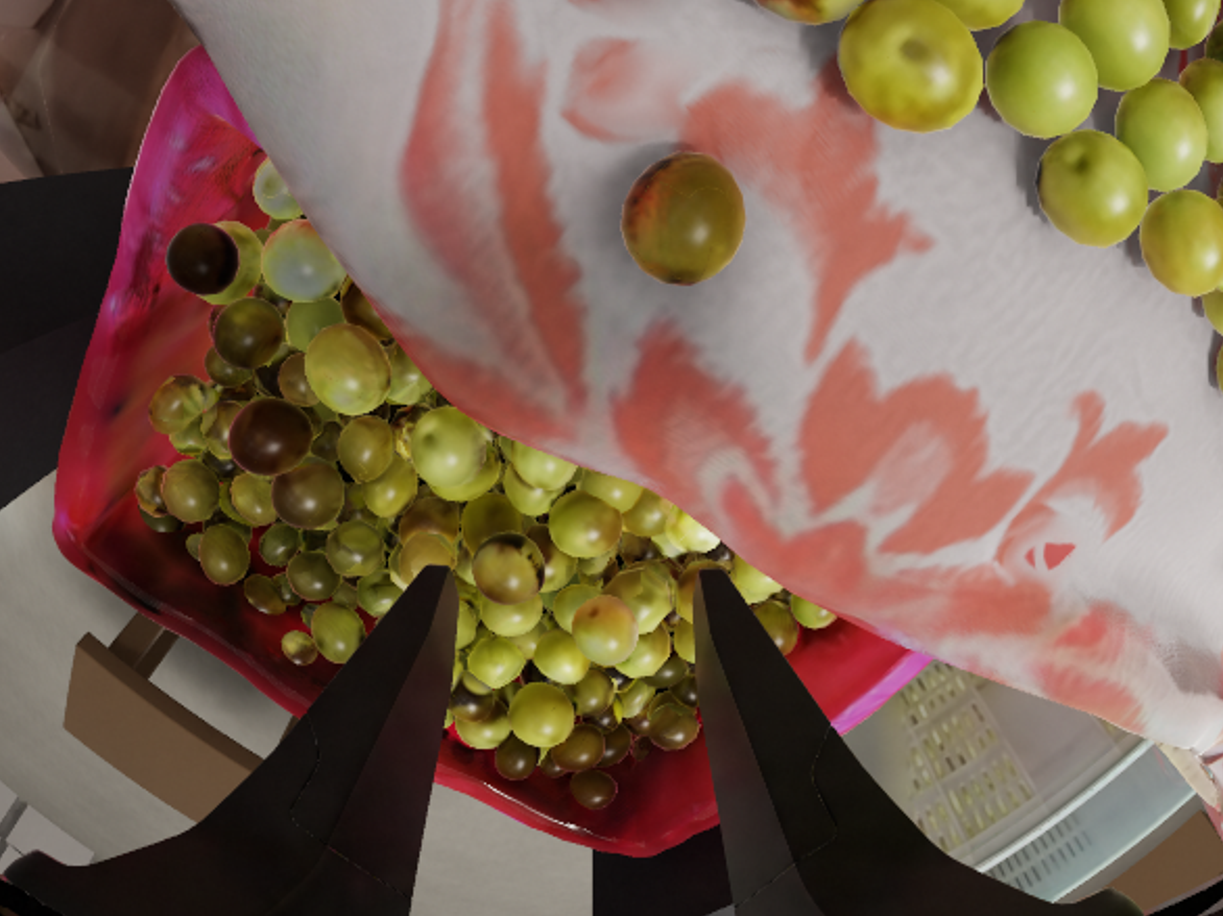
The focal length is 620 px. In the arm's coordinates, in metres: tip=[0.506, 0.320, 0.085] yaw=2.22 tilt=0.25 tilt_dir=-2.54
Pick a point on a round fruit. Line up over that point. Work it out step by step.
Round fruit: at (660, 222)
Spot straight below the gripper: (583, 409)
Offset right in the picture ≈ 0.016 m
Offset up in the picture ≈ 0.056 m
Picture right, in the arm's axes = (cos(yaw), sin(yaw)) = (cos(2.22), sin(2.22)) = (-0.605, 0.797)
Picture up, in the arm's axes = (-sin(yaw), cos(yaw)) = (-0.797, -0.605)
Move = offset right × picture right + offset up × picture up = 0.016 × (-0.605, 0.797) + 0.056 × (-0.797, -0.605) = (-0.054, -0.021) m
New position = tip + move = (0.506, 0.320) + (-0.054, -0.021) = (0.452, 0.299) m
Length of the move = √((-0.054)² + (-0.021)²) = 0.058 m
Lined up before moving (within 0.02 m)? 0.058 ≥ 0.02, so no
